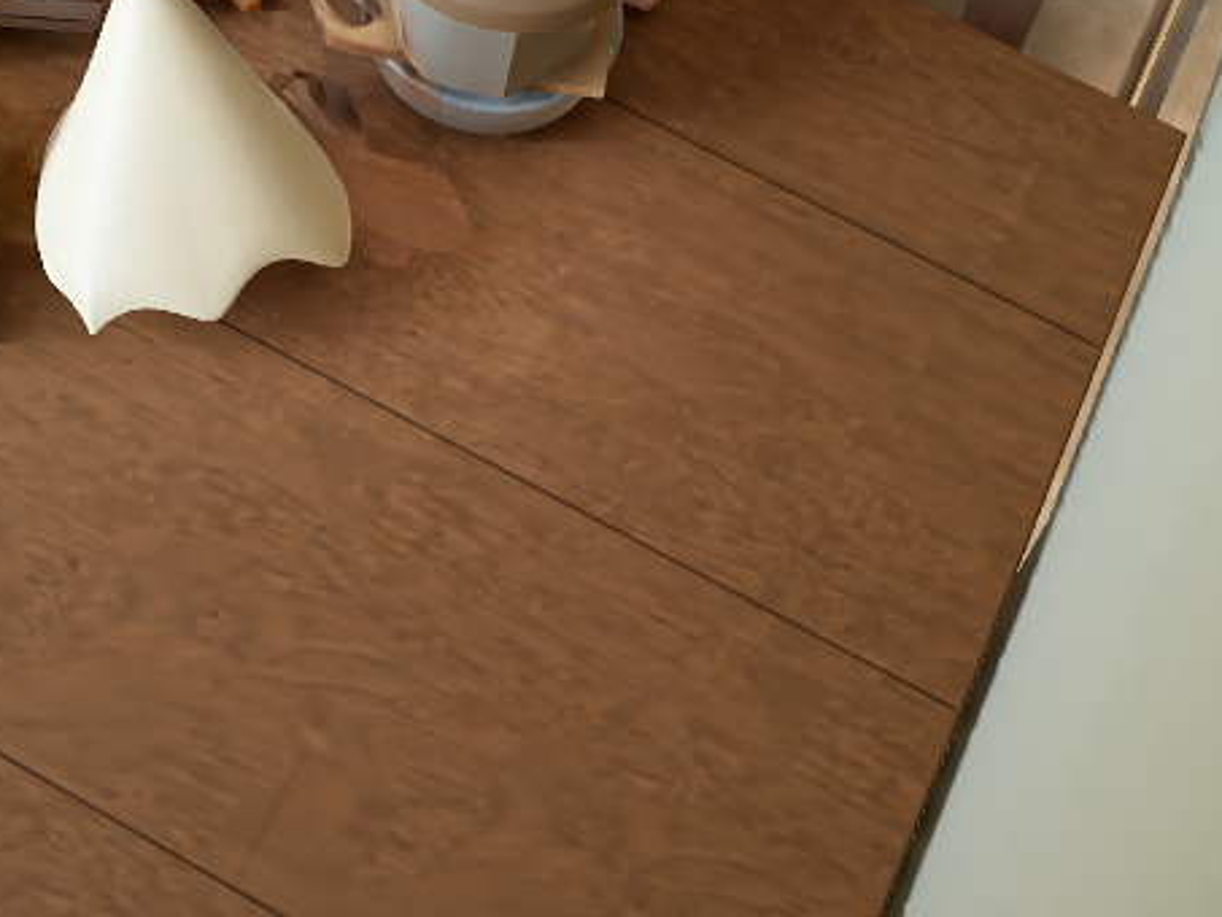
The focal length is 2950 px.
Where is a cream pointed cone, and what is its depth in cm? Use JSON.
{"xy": [160, 187], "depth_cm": 112.3}
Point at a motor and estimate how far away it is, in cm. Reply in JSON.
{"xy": [500, 6], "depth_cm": 116.5}
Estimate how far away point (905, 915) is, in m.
1.06
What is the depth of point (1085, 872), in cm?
66.9
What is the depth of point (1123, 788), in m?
0.67
